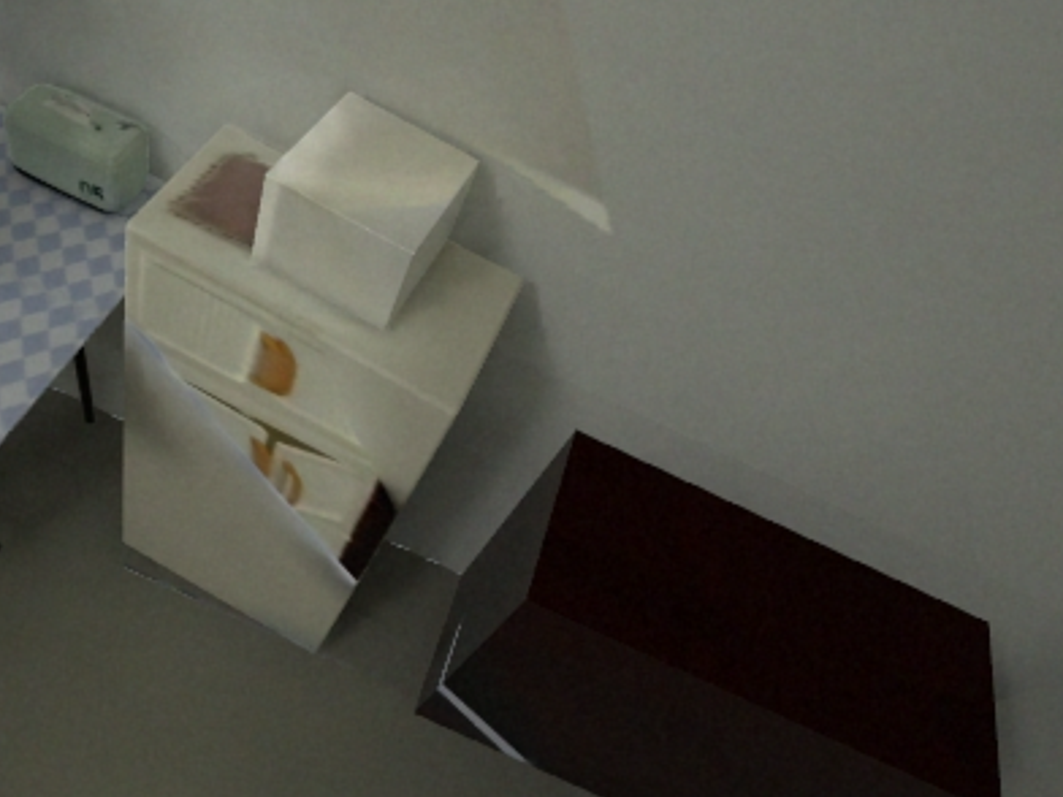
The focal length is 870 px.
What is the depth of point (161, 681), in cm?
166.0
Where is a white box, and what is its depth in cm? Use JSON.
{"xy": [397, 210], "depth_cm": 100.8}
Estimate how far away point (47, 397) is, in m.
1.907
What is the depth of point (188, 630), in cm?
172.5
